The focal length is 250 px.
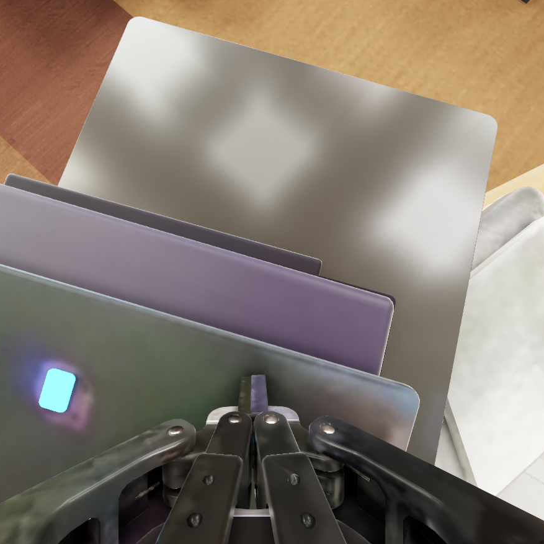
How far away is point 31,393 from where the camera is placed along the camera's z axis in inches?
4.78

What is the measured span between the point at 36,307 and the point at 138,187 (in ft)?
0.89

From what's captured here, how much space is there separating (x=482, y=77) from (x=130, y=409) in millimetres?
2033

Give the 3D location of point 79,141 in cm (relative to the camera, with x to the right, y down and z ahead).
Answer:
(-28.6, -19.2, 34.7)

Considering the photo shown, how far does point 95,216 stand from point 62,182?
0.26m

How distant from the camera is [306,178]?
371mm

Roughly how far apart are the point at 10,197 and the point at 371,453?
25.3 centimetres

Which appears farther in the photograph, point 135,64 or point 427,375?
point 135,64

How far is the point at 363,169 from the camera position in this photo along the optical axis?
38.1cm

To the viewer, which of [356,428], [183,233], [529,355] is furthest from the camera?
[529,355]

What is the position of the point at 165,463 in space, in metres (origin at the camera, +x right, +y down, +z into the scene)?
(-0.032, 0.058, 0.071)

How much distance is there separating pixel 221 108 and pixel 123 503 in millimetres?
442

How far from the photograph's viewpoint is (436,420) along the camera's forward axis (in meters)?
0.34

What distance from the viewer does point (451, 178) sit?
1.285 ft

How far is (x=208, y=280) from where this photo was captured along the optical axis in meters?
0.17

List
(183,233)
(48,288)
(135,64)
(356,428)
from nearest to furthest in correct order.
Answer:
(356,428)
(48,288)
(183,233)
(135,64)

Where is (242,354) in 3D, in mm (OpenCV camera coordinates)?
(-16, 44, 129)

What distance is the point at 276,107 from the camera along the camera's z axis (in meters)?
0.38

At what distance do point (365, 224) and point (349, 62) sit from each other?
142.6 centimetres

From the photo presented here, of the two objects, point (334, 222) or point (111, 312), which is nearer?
point (111, 312)

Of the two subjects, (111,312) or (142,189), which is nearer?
(111,312)

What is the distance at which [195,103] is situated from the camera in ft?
1.22

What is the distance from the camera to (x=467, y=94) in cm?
137.1
